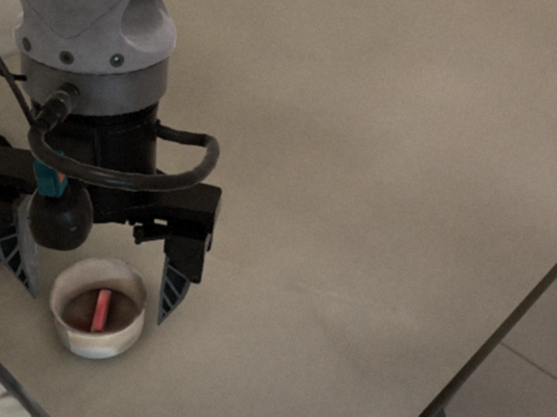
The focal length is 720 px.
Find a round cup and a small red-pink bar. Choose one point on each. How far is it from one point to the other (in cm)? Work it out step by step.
Round cup: at (69, 302), depth ≈ 49.2 cm
Small red-pink bar: at (103, 311), depth ≈ 47.4 cm
Gap across the image ≈ 2.6 cm
Depth gap = 49.2 − 47.4 = 1.8 cm
Total distance = √(gap across the image² + depth gap²) = √(2.6² + 1.8²) = 3.2 cm
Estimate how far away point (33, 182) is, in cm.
40.3
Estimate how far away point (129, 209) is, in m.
0.391
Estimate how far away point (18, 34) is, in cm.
34.4
